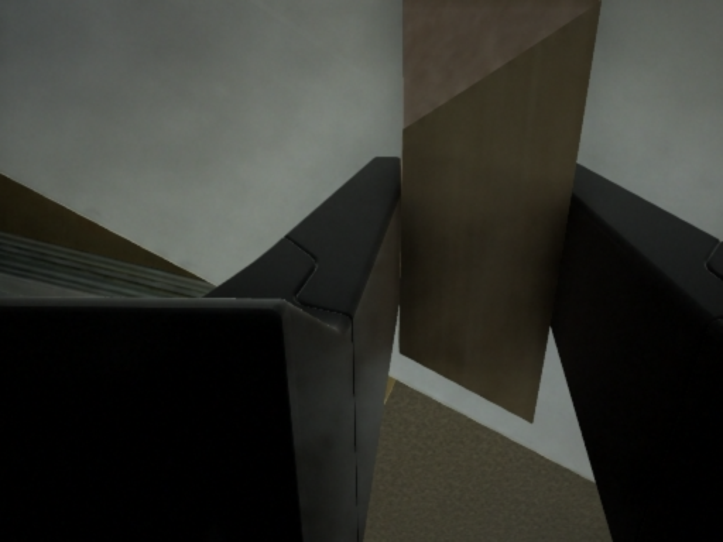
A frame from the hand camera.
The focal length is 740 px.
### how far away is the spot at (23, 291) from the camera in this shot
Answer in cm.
From the viewpoint of this photo, the spot at (23, 291) is 40.5cm away.

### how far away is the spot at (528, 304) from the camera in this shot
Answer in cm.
From the viewpoint of this photo, the spot at (528, 304) is 10.0cm away.

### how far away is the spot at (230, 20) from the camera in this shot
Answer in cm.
From the viewpoint of this photo, the spot at (230, 20) is 13.2cm away.

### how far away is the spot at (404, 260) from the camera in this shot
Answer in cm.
From the viewpoint of this photo, the spot at (404, 260) is 9.6cm away.

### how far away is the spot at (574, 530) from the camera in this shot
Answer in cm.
From the viewpoint of this photo, the spot at (574, 530) is 190.4cm away.

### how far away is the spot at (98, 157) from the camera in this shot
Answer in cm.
From the viewpoint of this photo, the spot at (98, 157) is 14.8cm away.

